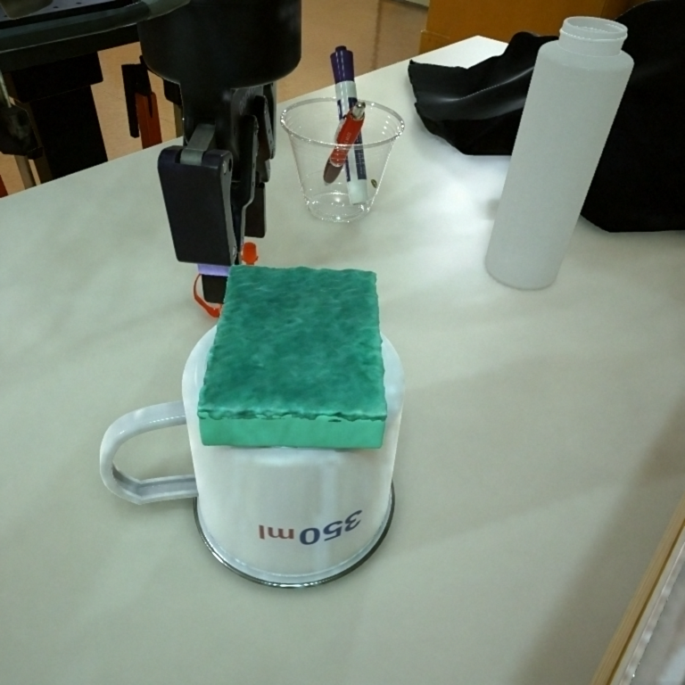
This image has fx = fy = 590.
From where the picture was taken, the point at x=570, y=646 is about 24.0 cm away.
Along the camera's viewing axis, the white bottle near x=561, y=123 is 34.1 cm out.
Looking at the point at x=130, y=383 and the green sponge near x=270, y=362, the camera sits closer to the green sponge near x=270, y=362.
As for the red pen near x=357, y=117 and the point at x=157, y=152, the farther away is the point at x=157, y=152.
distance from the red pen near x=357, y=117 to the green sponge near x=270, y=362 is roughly 24.5 cm
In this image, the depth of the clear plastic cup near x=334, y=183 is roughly 44.4 cm.
